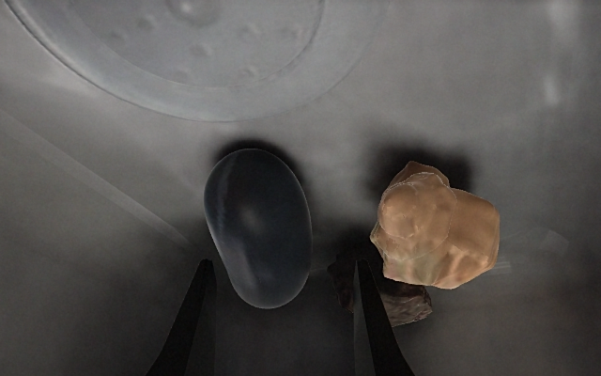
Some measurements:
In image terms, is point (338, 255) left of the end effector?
No

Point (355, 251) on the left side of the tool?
No

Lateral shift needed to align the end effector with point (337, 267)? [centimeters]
right by 1.7

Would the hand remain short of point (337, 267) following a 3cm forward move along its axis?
No

